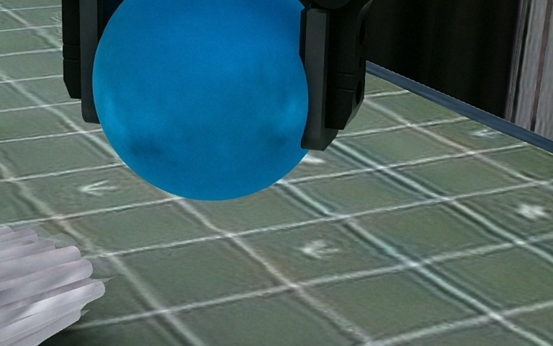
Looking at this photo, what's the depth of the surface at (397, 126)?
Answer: about 66.9 cm
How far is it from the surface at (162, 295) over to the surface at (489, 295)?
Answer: about 11.3 cm
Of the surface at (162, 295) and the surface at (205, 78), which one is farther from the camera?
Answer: the surface at (162, 295)
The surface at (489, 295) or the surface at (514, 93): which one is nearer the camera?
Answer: the surface at (489, 295)
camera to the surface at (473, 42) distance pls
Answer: about 110.5 cm
